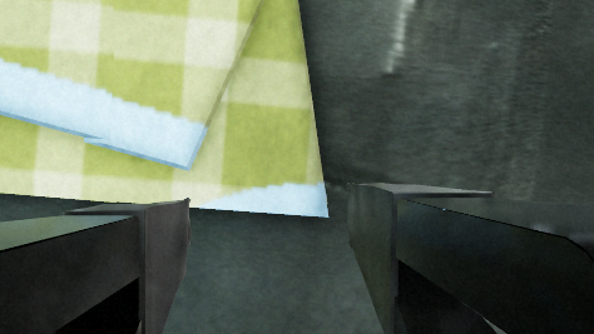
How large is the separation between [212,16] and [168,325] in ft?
0.32

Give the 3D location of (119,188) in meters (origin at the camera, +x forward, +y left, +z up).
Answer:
(0.182, 0.053, -0.006)

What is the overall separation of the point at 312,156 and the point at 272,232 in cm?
2.9

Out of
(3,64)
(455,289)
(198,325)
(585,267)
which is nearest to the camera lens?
(585,267)

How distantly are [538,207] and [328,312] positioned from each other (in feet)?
0.45

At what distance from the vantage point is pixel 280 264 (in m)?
0.20

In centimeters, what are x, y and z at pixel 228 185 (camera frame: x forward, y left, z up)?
(18.5, 2.1, -0.6)

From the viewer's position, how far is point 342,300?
198mm

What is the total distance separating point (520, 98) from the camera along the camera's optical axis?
0.20 m

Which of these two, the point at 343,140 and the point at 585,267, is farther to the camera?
the point at 343,140

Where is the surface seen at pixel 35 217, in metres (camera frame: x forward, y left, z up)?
(0.187, 0.081, -0.016)

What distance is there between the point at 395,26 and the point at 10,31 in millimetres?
118

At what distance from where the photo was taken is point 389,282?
0.300 feet

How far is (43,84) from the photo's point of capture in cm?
17.4

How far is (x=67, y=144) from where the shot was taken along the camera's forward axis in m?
0.18

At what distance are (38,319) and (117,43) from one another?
0.437ft

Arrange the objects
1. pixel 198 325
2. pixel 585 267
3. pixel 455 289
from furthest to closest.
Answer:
pixel 198 325 > pixel 455 289 > pixel 585 267

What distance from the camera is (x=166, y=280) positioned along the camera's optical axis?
3.90 inches

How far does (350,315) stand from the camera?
19.8 cm

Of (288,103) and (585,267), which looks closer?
(585,267)

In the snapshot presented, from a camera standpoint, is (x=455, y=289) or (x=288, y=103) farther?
(x=288, y=103)

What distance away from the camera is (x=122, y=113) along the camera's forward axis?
17.7 centimetres

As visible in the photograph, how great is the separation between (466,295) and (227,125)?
0.13 meters
